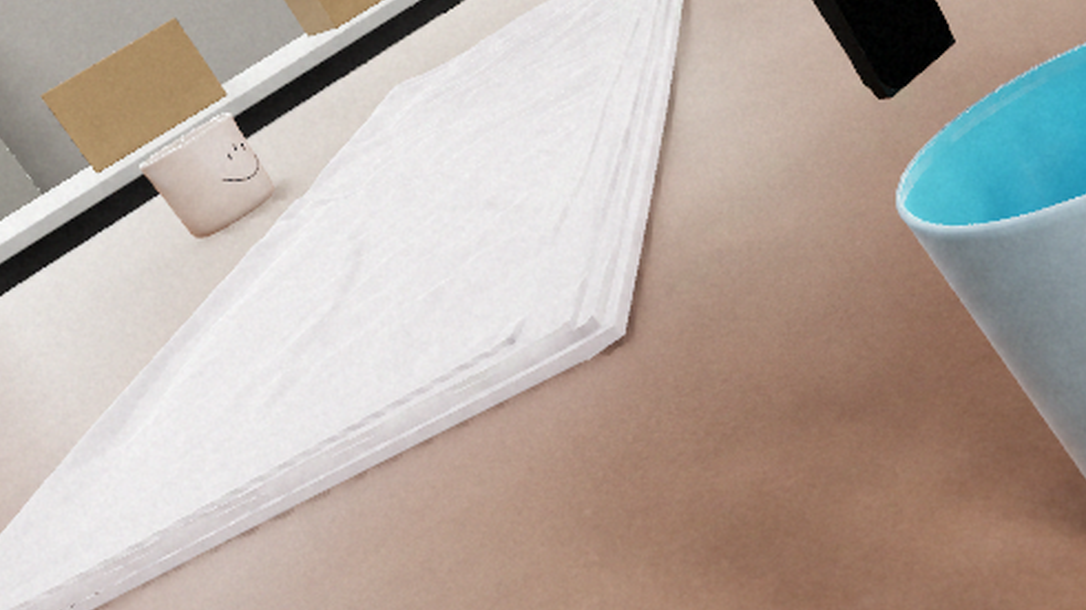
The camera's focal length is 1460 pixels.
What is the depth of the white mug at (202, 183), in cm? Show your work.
Actual size: about 8.7 cm
Opposite edges: (168, 205), (253, 151)
Apparent size = sqrt((253 - 168)^2 + (205 - 151)^2) = 101 px
Depth = focal length * actual size / apparent size = 1460 * 8.7 / 101 = 125.8 cm
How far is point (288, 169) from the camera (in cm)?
145.1
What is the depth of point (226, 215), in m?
1.300
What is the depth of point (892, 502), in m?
0.342
